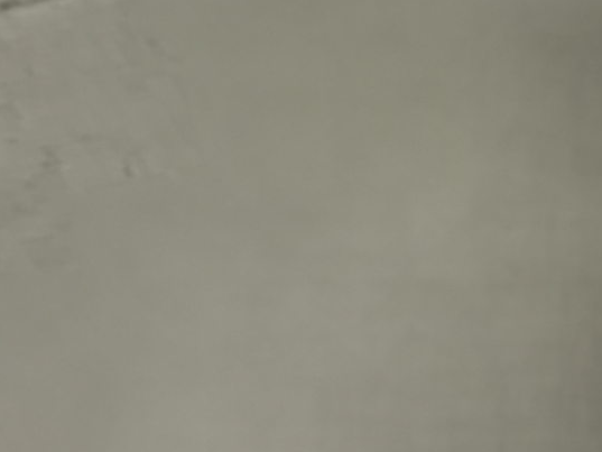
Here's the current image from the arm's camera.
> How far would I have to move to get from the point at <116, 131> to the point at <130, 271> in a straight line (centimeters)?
8.6 centimeters
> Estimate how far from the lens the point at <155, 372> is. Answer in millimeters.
733 millimeters
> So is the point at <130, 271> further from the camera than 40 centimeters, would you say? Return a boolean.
true
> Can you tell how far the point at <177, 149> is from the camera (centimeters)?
80.2 centimeters
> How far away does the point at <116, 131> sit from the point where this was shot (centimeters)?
80.7 centimeters
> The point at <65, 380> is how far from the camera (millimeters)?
730 millimeters
